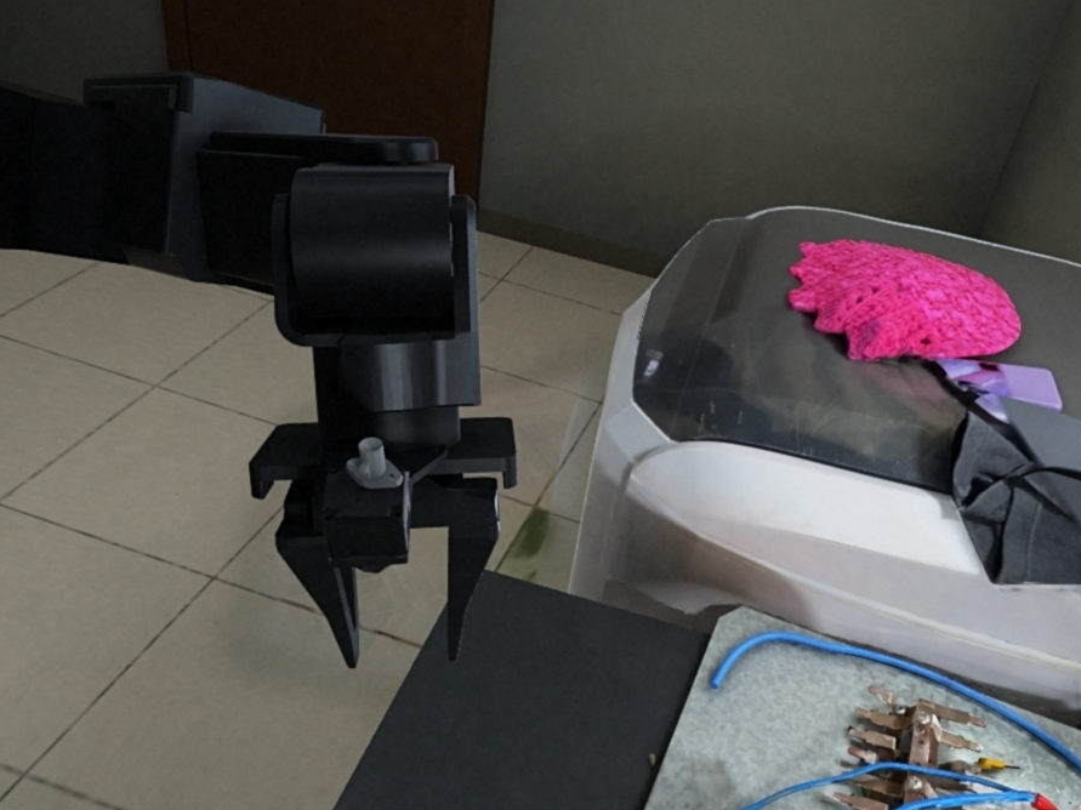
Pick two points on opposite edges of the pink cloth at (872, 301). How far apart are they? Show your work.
True size ≈ 22.0 cm
Edge pixels: (788, 294), (1015, 313)
Size in the image = sqrt((1015 - 788)^2 + (313 - 294)^2) = 228 px
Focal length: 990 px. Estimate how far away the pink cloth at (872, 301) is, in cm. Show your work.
Depth = focal length * true size / size in the image = 990 * 22.0 / 228 = 95.5 cm
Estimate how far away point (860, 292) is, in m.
0.88
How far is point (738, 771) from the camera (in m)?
0.66
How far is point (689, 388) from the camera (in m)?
0.84
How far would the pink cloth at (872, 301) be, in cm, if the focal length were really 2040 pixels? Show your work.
Depth = focal length * true size / size in the image = 2040 * 22.0 / 228 = 196.8 cm
